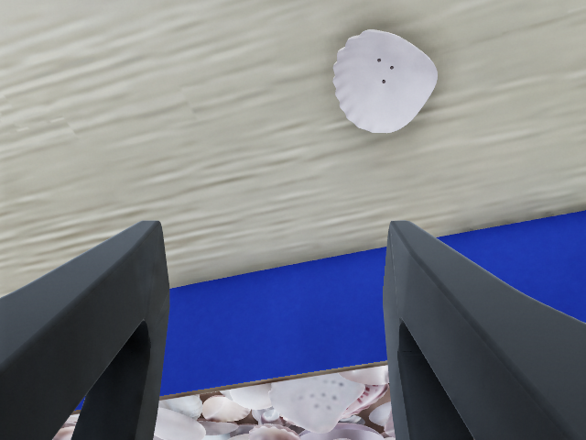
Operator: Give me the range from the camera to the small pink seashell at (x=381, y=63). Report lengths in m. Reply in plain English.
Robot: Along the camera's viewing axis, the small pink seashell at (x=381, y=63) is 0.163 meters out.
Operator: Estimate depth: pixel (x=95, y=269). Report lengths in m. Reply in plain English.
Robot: Seen from the camera, pixel (x=95, y=269) lies at a depth of 0.071 meters.
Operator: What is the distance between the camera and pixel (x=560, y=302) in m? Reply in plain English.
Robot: Pixel (x=560, y=302) sits 0.181 meters from the camera.
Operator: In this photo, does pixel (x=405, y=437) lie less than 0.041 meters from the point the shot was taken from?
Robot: No
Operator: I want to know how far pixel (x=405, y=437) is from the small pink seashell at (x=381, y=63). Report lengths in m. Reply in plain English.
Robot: The direct distance between pixel (x=405, y=437) and the small pink seashell at (x=381, y=63) works out to 0.101 meters.
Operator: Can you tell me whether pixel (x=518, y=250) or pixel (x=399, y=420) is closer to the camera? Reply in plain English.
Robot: Looking at pixel (x=518, y=250) and pixel (x=399, y=420), what sits nearer the lens is pixel (x=399, y=420).
